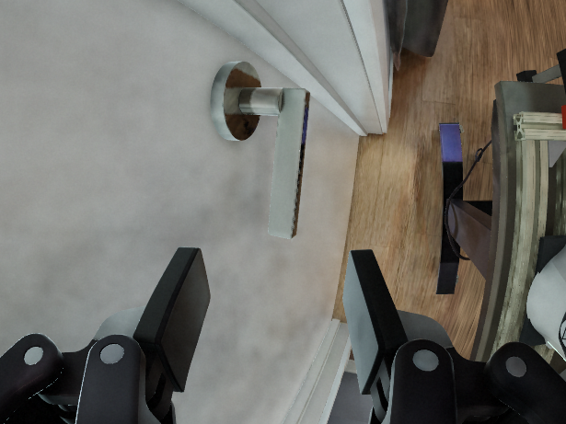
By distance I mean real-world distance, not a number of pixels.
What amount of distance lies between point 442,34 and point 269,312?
1170mm

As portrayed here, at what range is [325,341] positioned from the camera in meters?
1.076

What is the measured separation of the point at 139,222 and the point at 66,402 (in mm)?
133

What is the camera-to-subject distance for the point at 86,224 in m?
0.125

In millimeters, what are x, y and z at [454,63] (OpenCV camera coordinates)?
(667, -572, 901)

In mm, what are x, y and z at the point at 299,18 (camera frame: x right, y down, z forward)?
(12, -148, 190)

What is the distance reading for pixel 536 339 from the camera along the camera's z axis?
0.294 m

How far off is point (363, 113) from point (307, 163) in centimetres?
25.1

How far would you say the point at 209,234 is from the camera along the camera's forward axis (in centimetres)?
23.9

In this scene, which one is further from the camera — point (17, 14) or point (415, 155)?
point (415, 155)

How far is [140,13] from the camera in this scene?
4.82 inches

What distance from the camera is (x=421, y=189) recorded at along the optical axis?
3.405 ft

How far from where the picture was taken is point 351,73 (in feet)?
1.063

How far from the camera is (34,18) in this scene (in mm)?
70

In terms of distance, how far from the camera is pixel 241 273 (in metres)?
0.309

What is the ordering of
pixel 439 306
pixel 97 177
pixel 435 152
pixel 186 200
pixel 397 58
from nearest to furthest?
pixel 97 177, pixel 186 200, pixel 397 58, pixel 435 152, pixel 439 306

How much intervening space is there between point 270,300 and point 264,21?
351 millimetres

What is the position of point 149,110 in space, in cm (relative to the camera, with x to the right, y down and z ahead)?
(-7.8, -5.8, 15.2)

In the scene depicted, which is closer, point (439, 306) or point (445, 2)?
point (445, 2)

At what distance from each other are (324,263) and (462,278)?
26.60 inches

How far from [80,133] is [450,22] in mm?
1295

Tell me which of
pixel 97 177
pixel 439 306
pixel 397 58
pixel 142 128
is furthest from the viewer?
pixel 439 306

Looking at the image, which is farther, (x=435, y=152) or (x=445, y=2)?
(x=435, y=152)
